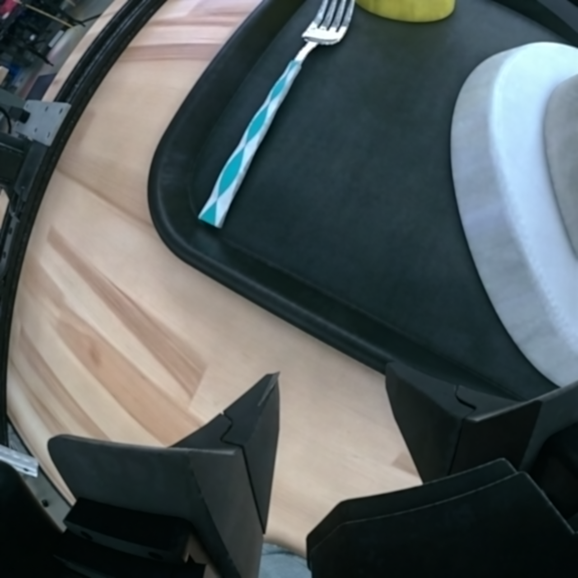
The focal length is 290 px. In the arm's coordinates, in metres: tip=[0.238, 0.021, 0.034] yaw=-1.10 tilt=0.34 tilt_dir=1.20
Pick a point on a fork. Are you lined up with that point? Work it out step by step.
Fork: at (254, 135)
Spot straight below the gripper: (342, 355)
Error right in the picture ≈ -0.037 m
Error up in the picture ≈ 0.133 m
Picture right, in the arm's axes = (cos(yaw), sin(yaw)) = (cos(-1.10), sin(-1.10)) = (0.454, -0.891)
Picture up, in the arm's axes = (-sin(yaw), cos(yaw)) = (0.891, 0.454)
Move = error right × picture right + error up × picture up = -0.037 × (0.454, -0.891) + 0.133 × (0.891, 0.454) = (0.102, 0.093) m
Target = tip + move = (0.238, 0.021) + (0.102, 0.093) = (0.340, 0.114) m
Distance to move = √(0.102² + 0.093²) = 0.138 m
Lined up (within 0.02 m)? 0.138 ≥ 0.02, so no
